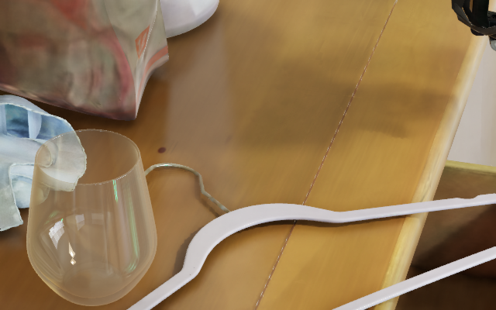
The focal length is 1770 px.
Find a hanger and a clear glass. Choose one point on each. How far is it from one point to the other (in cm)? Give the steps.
Hanger: pixel (185, 275), depth ≈ 124.8 cm
Clear glass: pixel (108, 193), depth ≈ 116.7 cm
Gap in the image plane ≈ 7.7 cm
Depth gap = 124.8 - 116.7 = 8.1 cm
Distance = √(gap in the image plane² + depth gap²) = √(7.7² + 8.1²) = 11.2 cm
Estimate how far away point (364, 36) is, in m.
1.567
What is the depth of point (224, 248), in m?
1.290
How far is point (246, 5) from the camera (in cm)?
161.6
